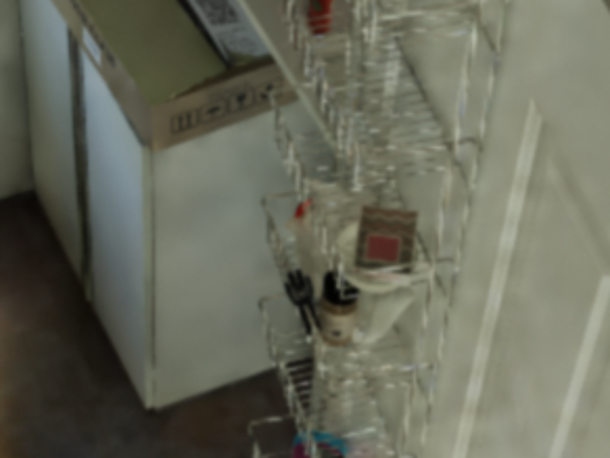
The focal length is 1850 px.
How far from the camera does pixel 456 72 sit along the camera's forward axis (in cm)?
187.6

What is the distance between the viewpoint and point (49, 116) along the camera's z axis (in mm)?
3661

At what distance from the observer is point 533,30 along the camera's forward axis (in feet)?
5.410

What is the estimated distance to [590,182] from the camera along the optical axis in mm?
1596

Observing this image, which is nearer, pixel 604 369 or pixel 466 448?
pixel 604 369

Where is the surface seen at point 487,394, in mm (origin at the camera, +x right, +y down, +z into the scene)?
(198, 179, 2005)

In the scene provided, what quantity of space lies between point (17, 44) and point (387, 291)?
177.0 cm

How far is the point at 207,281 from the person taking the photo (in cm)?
344.2

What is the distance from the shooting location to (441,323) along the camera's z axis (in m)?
2.084

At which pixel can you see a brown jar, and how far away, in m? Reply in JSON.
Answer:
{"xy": [337, 329], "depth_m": 2.191}

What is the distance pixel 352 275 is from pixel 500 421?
221 millimetres

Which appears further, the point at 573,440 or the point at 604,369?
the point at 573,440

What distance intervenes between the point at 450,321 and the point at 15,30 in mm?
1837

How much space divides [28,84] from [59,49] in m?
0.362

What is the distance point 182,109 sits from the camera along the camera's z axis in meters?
3.016

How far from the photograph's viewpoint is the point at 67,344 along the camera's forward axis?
3.766 m

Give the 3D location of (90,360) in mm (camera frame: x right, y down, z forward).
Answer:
(-435, 268, 3743)

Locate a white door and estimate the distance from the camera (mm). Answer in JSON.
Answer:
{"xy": [554, 170], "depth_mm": 1686}

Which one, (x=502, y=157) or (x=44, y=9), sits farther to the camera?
(x=44, y=9)
